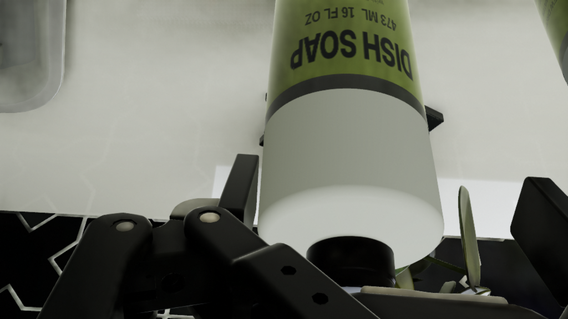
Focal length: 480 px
The surface at [233, 317] lies at roughly 10.0 centimetres from the camera.
From the surface at [244, 186] to the surface at [324, 55] it is 6.1 centimetres.
Measured from the camera, the surface at [244, 186] is 13.3 centimetres away.
From the lens, the surface at [324, 55] is about 16.7 centimetres away.
Along the viewing axis, the surface at [138, 113] lies beyond the surface at [354, 35] by 21.2 centimetres.
